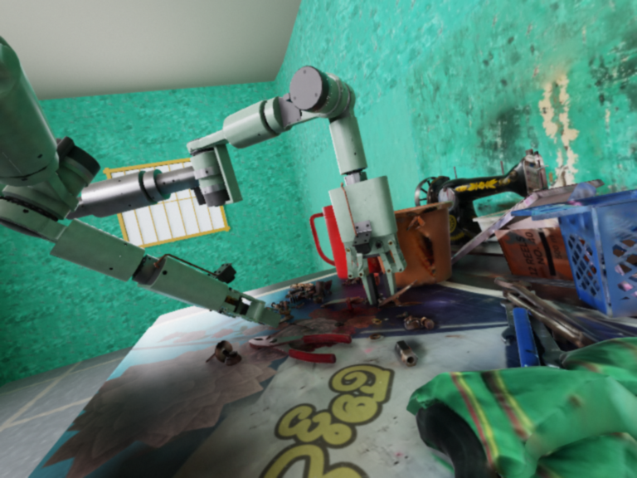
1. Which of these two is further from the camera: the surface at [436, 134], the small blue plastic basket at [590, 223]?
Options: the surface at [436, 134] | the small blue plastic basket at [590, 223]
the surface at [436, 134]
2. How far does the camera sit from the metal spanners at [542, 317]?
Options: 313 mm | 68 mm | 32 mm | 146 mm
313 mm
3. How much further away from here is the surface at [306, 73] than the surface at [46, 470]?
Options: 251 mm | 133 mm | 71 mm
133 mm
